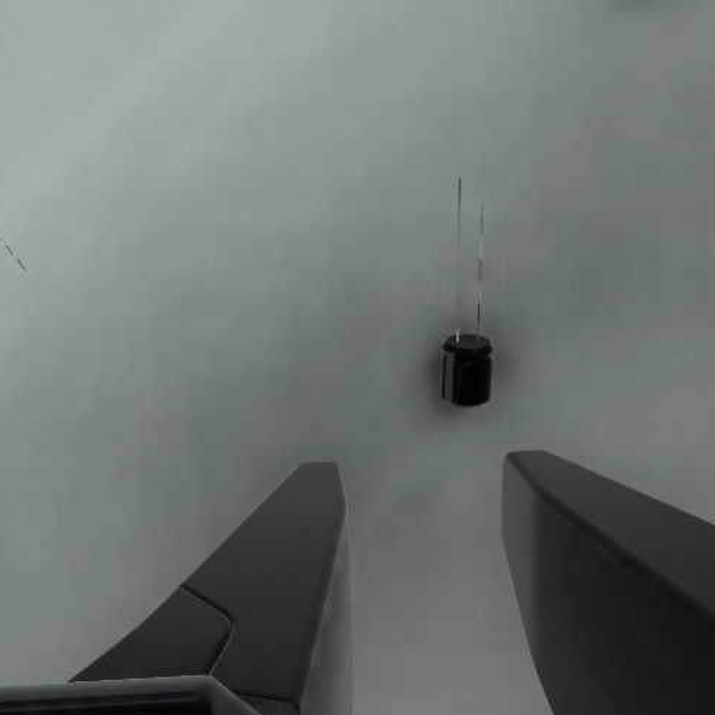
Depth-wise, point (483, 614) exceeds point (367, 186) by 2 cm.
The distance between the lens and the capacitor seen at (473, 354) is 13 cm.
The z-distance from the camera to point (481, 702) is 16 cm.
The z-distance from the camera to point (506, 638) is 15 cm.
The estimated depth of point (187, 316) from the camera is 13 cm.
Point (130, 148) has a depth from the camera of 12 cm.
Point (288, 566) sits 8 cm from the camera.
